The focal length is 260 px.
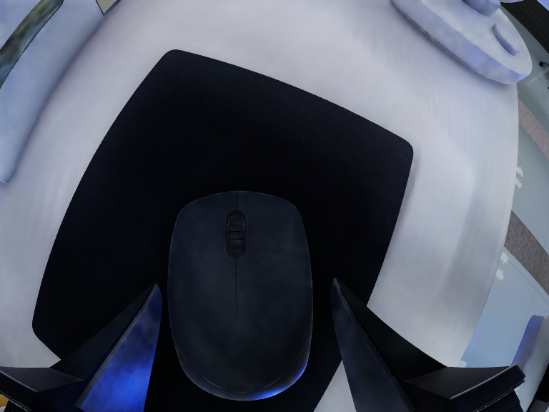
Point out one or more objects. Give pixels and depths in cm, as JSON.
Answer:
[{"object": "black mouse", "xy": [236, 261], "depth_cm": 9.5}]

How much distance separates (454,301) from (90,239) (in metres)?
0.22

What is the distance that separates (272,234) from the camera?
103 millimetres

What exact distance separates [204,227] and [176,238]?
0.01 meters

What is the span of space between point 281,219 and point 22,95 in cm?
20.4

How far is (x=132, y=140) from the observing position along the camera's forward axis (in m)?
0.13

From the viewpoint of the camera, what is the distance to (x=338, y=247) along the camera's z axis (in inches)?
5.00

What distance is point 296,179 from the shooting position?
0.13m

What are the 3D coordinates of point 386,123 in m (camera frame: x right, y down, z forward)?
(0.071, -0.052, 0.148)

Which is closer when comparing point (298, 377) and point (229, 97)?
point (298, 377)

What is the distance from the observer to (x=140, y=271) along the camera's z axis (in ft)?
0.39

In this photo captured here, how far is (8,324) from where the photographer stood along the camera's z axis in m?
0.10

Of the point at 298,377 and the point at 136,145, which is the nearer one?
the point at 298,377

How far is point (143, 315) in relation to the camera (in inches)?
3.23

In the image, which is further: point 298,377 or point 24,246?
point 24,246

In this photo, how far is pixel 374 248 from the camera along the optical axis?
12.8 cm

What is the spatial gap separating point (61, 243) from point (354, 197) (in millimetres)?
172

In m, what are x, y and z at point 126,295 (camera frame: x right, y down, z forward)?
(-0.078, 0.047, 0.114)
